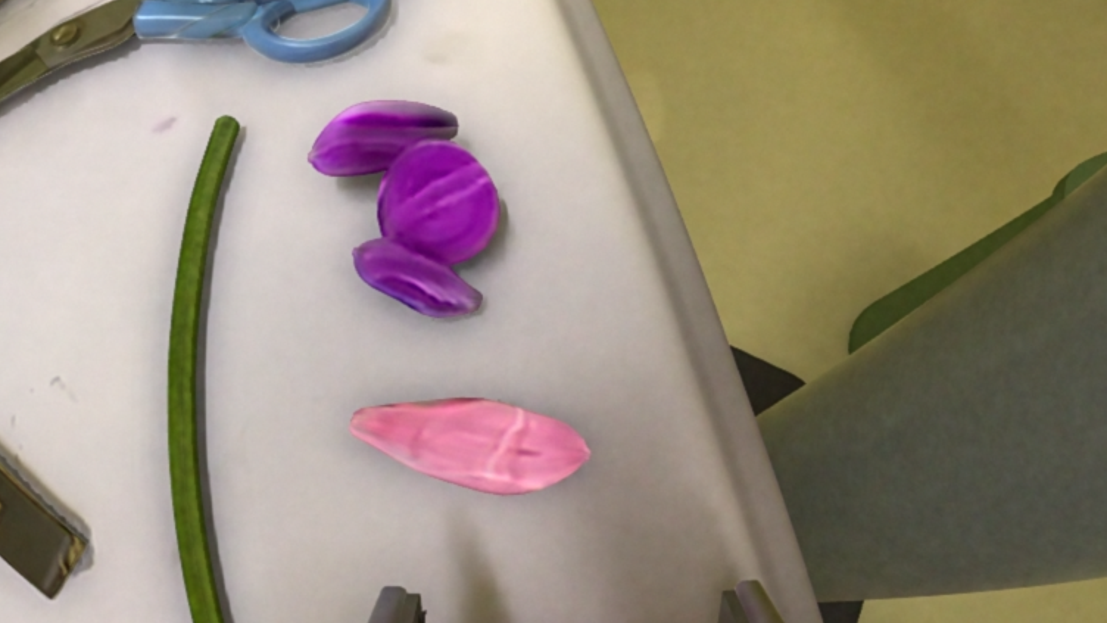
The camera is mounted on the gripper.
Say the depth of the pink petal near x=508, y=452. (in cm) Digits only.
16.3

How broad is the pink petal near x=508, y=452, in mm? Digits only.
21

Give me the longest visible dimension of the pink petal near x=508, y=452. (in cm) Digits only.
5.1

